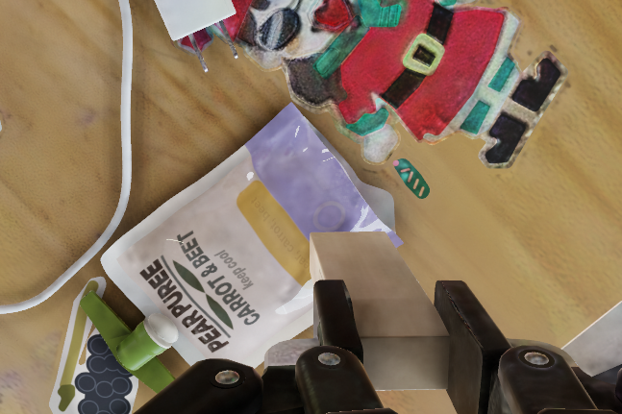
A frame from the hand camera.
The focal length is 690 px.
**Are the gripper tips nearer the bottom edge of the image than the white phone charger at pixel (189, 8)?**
Yes.

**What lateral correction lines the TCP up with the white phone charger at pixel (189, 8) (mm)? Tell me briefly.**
About 57 mm to the left.

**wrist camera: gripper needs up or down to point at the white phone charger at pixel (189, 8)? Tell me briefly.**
Move the hand up.

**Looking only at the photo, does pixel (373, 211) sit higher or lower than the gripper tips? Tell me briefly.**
In the photo, pixel (373, 211) appears higher than the gripper tips.

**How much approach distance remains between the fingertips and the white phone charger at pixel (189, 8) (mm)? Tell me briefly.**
Around 103 mm to go.

